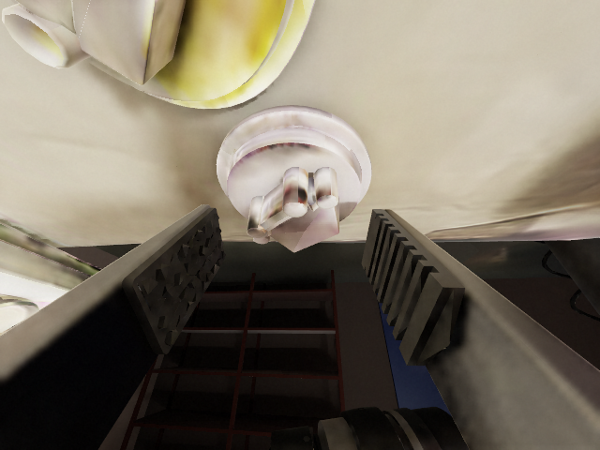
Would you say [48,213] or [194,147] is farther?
[48,213]

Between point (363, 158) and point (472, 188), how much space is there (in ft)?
0.20

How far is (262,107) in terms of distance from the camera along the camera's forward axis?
0.207ft

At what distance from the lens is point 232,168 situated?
0.07m

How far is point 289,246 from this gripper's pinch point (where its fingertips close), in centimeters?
1.6

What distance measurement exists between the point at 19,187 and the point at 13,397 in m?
0.14

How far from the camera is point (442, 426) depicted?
0.518ft

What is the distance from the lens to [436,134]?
70 mm

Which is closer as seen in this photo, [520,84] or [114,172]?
[520,84]

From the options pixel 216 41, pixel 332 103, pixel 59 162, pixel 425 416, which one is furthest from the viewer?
pixel 425 416

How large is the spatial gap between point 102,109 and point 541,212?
0.679 feet

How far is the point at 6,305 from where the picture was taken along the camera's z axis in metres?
0.16

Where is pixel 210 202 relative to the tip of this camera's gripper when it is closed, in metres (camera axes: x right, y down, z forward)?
(-0.047, -0.017, 0.031)

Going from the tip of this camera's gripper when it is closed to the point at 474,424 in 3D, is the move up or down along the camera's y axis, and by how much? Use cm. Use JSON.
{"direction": "down", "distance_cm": 2.8}

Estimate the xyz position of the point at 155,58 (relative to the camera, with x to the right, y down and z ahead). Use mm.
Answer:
(-25, -29, 33)

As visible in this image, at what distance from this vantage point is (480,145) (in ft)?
0.24

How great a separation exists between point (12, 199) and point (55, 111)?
9.0cm

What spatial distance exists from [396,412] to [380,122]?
235 millimetres

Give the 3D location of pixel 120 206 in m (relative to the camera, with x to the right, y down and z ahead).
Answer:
(-0.103, -0.010, 0.111)

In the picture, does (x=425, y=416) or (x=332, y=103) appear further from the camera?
(x=425, y=416)

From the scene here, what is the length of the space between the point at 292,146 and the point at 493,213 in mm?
122

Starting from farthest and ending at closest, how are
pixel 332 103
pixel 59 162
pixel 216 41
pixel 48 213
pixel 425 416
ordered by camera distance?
1. pixel 425 416
2. pixel 48 213
3. pixel 59 162
4. pixel 332 103
5. pixel 216 41

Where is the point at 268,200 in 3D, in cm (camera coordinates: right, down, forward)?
(-1.2, -1.0, 7.6)

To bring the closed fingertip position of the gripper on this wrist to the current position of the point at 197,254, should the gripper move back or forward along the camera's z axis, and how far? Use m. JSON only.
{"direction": "back", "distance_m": 0.019}

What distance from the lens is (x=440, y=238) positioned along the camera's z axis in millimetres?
139

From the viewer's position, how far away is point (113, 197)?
10.4 cm

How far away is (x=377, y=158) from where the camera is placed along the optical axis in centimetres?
7.9
